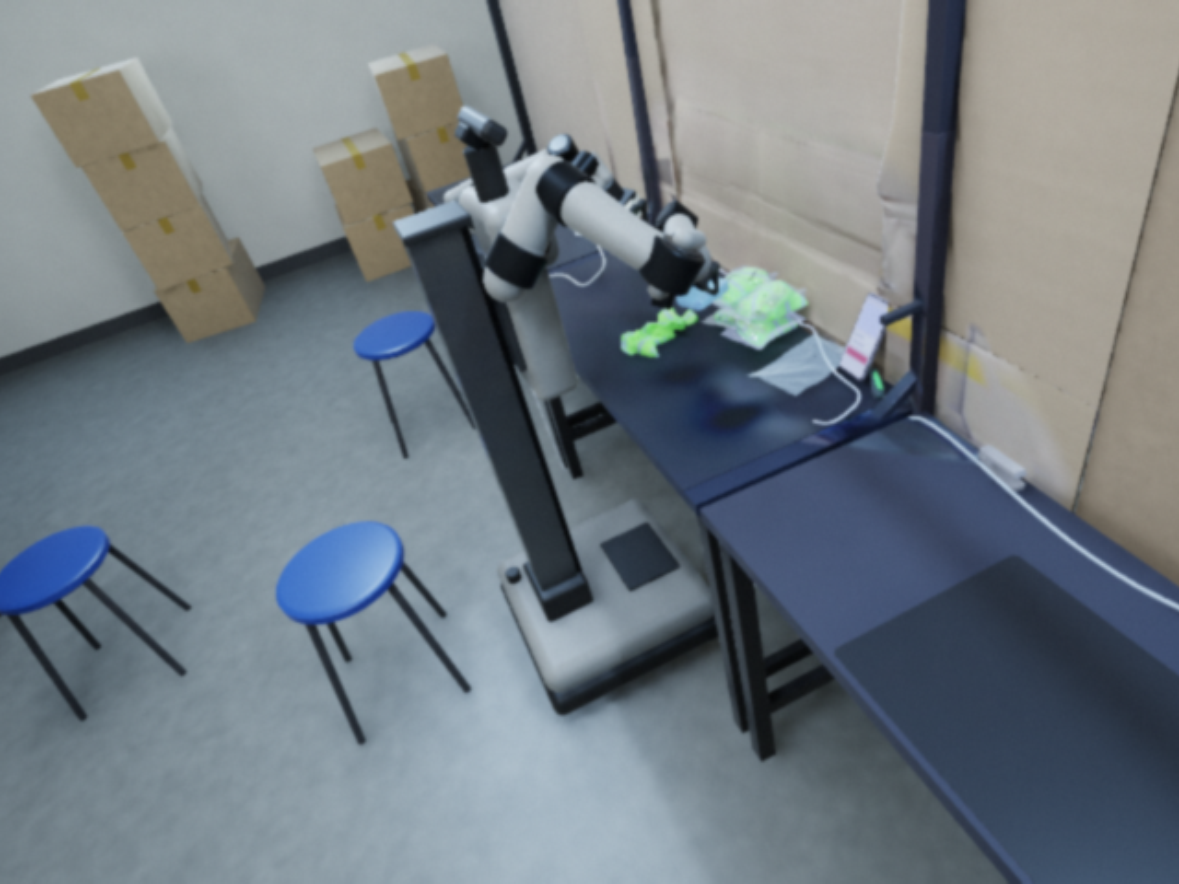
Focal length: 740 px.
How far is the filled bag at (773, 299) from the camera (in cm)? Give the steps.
True span ≈ 15.6 cm
Edge pixels: (733, 318), (797, 289)
Apparent span = √((797 − 733)² + (318 − 289)²) = 70 px
Depth = focal length × true span / apparent span = 740 × 15.6 / 70 = 164.9 cm
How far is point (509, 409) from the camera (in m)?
1.543
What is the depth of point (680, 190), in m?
2.097
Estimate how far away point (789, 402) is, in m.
1.475
